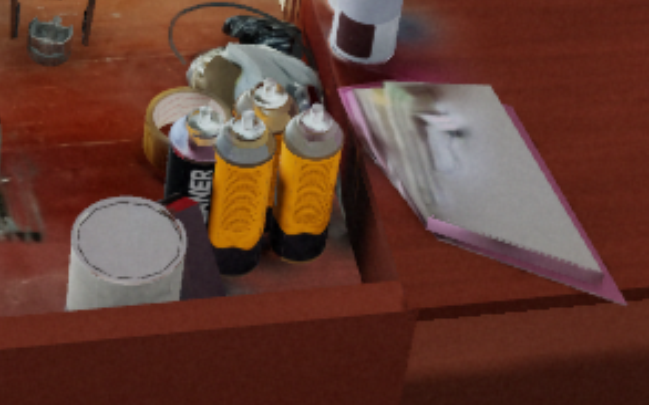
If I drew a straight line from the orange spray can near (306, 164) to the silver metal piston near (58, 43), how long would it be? Straight line: 40 cm.
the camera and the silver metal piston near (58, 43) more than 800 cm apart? Nope.
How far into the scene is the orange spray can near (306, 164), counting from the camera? 310 cm.
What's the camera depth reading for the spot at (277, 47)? 336 cm.
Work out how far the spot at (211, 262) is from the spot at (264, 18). Estimated: 43 cm.
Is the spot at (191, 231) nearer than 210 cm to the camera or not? Nope.
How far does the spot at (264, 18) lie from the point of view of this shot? It's 343 cm away.
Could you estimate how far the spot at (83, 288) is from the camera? I'd estimate 304 cm.
